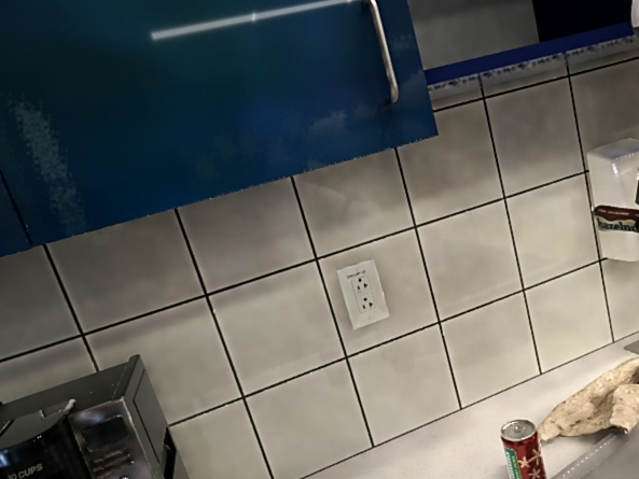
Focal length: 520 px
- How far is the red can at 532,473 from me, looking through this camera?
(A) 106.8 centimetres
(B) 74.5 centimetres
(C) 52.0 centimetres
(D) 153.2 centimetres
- B
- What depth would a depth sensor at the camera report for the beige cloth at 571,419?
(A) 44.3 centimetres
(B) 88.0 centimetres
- B
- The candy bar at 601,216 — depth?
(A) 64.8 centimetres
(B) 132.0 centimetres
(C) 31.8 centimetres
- A
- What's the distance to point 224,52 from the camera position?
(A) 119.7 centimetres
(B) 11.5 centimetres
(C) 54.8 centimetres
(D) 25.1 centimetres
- C
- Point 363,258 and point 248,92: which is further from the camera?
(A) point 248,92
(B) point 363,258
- B
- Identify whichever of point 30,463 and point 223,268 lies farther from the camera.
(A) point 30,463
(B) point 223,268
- B
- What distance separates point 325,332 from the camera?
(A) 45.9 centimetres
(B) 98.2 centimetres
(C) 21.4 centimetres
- B
